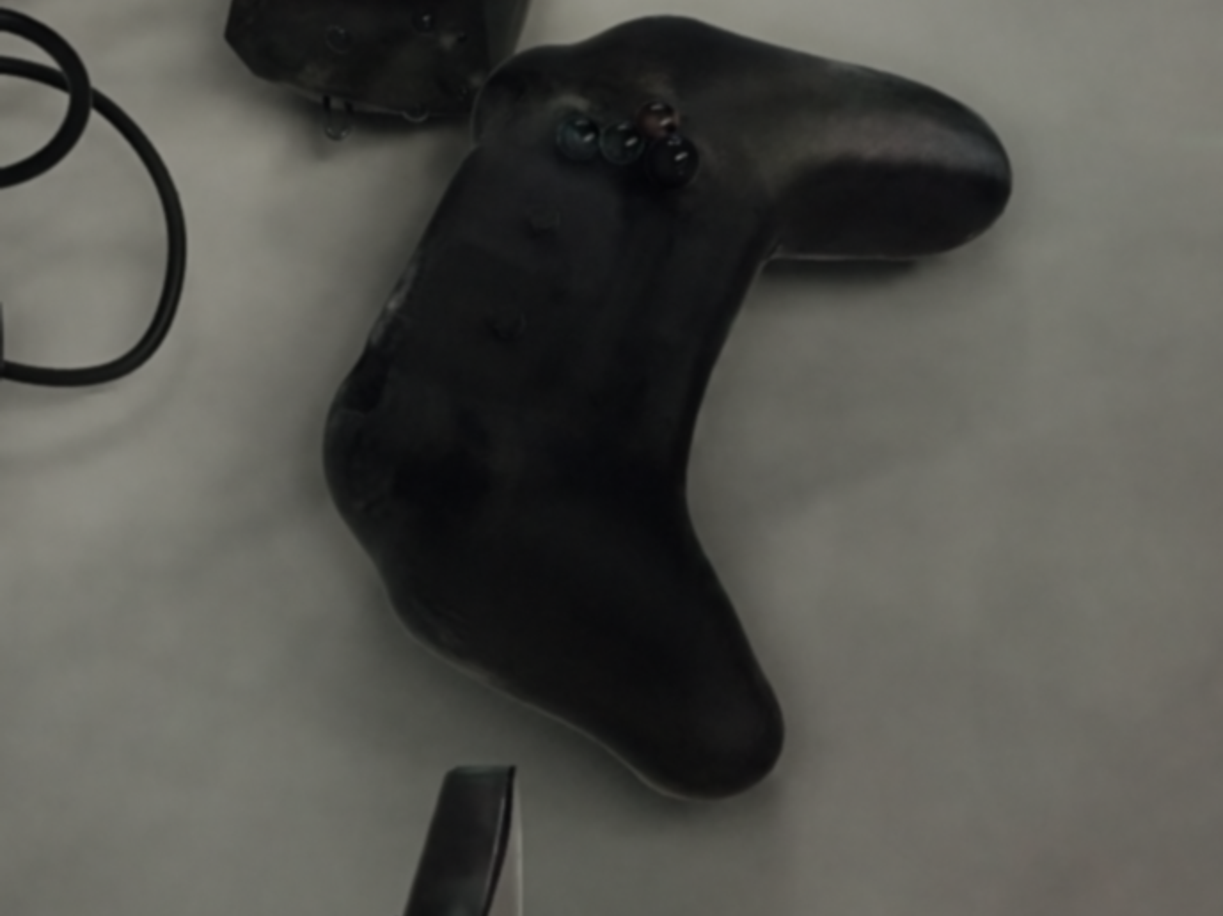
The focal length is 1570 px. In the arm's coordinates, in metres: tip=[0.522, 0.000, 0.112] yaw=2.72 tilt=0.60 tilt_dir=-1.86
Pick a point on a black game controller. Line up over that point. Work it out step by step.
Black game controller: pixel (639, 229)
Going straight down, the gripper lands at: (860, 898)
Gap right in the picture ≈ -0.038 m
Gap up in the picture ≈ 0.124 m
Picture right, in the arm's axes = (cos(yaw), sin(yaw)) = (cos(2.72), sin(2.72)) = (-0.912, 0.409)
Picture up, in the arm's axes = (-sin(yaw), cos(yaw)) = (-0.409, -0.912)
Move = gap right × picture right + gap up × picture up = -0.038 × (-0.912, 0.409) + 0.124 × (-0.409, -0.912) = (-0.016, -0.129) m
New position = tip + move = (0.522, 0.000) + (-0.016, -0.129) = (0.506, -0.129) m
Length of the move = √((-0.016)² + (-0.129)²) = 0.130 m
Lined up before the move (within 0.02 m)? 0.130 ≥ 0.02, so no
